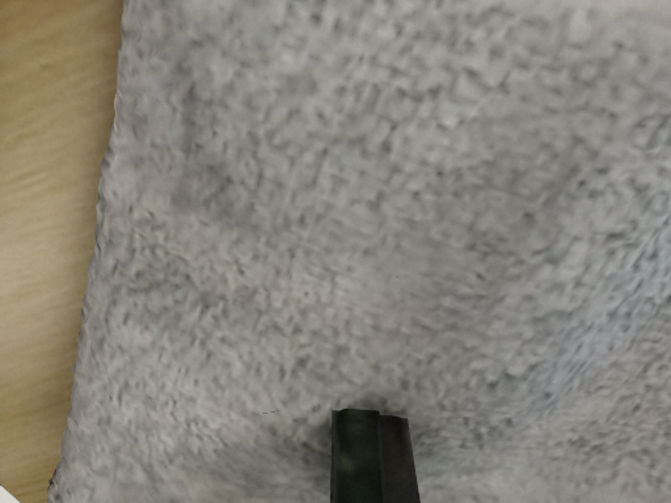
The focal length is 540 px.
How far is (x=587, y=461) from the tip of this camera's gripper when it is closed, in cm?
4.3

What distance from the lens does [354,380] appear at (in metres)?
0.082

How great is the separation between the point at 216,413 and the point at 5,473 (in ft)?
0.284

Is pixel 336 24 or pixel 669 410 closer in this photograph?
pixel 336 24

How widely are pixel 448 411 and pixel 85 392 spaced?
64mm

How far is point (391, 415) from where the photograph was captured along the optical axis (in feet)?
0.276

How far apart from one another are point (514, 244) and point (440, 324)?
16 mm

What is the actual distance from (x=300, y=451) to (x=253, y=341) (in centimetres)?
2.1

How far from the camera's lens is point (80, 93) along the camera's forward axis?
3.48 inches

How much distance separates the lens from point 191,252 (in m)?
0.081

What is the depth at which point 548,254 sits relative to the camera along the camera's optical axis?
0.227ft

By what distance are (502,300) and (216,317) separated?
0.042 metres

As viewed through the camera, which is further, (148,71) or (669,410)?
(669,410)

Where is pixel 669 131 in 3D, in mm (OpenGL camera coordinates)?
(39, 14, -63)

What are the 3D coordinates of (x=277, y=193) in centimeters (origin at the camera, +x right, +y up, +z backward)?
(-0.8, 0.8, -7.1)

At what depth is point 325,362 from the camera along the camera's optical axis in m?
0.082

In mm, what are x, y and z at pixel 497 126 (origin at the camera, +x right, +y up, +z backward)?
(19, 14, -63)

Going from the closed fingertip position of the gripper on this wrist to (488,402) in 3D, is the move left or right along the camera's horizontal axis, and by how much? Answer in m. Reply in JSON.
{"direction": "right", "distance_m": 0.018}

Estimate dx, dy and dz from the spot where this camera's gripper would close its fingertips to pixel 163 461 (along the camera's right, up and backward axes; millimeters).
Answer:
(-37, -6, -6)

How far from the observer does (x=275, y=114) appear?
65mm

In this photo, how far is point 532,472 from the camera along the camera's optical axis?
0.100 metres

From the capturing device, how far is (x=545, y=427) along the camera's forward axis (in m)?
0.091
